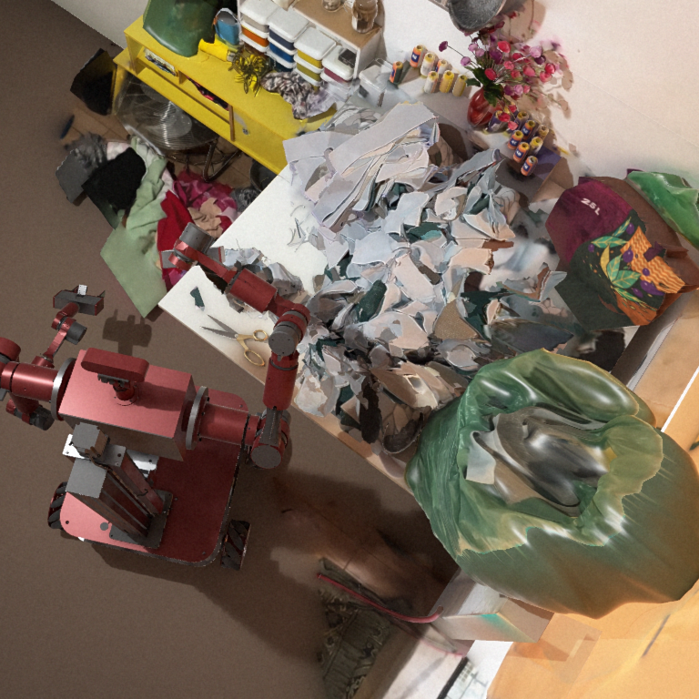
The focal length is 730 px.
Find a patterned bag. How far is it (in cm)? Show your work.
Location: (610, 289)
Opposite edges: (565, 190), (656, 318)
Span in the image = √((656 − 565)² + (318 − 190)²) = 157 px
Physical span ≈ 47.4 cm
Distance = focal length × physical span / span in the image = 730 × 47.4 / 157 = 220.4 cm
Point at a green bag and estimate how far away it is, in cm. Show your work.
Location: (159, 16)
Opposite edges: (143, 25), (212, 30)
Span in the image = √((212 − 143)² + (30 − 25)²) = 69 px
Physical span ≈ 25.4 cm
Distance = focal length × physical span / span in the image = 730 × 25.4 / 69 = 268.7 cm
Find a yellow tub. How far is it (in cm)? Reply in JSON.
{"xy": [309, 44], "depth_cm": 253.6}
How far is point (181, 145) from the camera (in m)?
3.246
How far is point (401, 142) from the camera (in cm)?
212.4
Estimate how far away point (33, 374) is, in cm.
196.6
